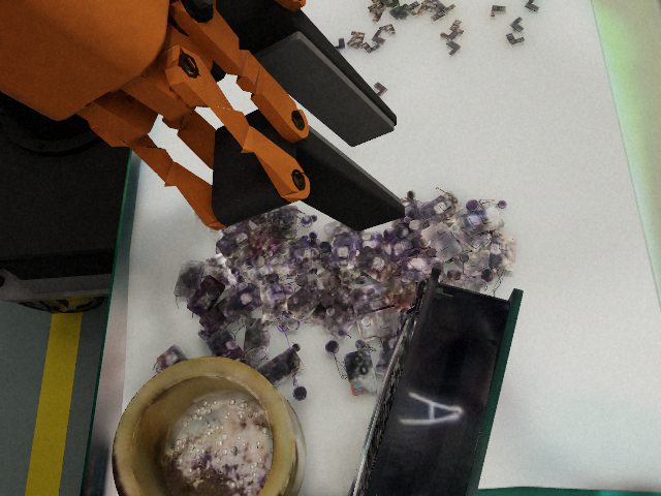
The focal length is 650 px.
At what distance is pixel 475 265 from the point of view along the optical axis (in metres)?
0.39

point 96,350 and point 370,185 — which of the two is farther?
point 96,350

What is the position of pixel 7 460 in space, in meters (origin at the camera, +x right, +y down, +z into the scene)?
(-0.547, 0.360, 1.094)

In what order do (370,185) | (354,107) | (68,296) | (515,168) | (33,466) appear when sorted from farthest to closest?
(33,466) > (68,296) > (515,168) > (354,107) > (370,185)

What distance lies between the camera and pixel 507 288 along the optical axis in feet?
1.25

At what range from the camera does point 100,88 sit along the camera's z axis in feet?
0.45

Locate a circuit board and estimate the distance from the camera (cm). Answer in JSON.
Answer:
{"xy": [295, 262], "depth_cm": 40.1}

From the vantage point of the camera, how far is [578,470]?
0.34 meters

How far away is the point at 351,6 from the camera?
0.49m

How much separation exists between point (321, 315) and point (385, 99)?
0.16m

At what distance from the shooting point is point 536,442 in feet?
1.13

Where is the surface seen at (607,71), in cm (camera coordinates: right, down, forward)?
(18.7, -11.9, 43.5)

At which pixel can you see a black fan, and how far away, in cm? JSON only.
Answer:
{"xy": [452, 380], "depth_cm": 24.7}

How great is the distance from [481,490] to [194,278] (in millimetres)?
208

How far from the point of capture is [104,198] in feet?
2.64

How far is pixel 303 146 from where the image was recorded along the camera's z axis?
18.7 cm

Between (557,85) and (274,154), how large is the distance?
13.03 inches

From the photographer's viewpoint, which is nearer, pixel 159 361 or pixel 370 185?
pixel 370 185

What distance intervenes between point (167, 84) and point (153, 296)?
0.928ft
